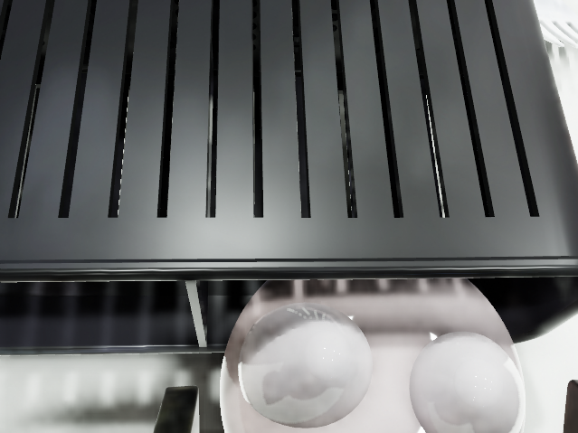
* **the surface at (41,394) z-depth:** 18.2 cm
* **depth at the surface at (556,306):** 16.8 cm
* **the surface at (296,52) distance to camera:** 21.5 cm
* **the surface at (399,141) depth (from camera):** 14.8 cm
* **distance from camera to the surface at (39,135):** 14.2 cm
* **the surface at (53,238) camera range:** 13.1 cm
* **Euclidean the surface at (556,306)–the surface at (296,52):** 11.2 cm
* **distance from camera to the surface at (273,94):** 15.1 cm
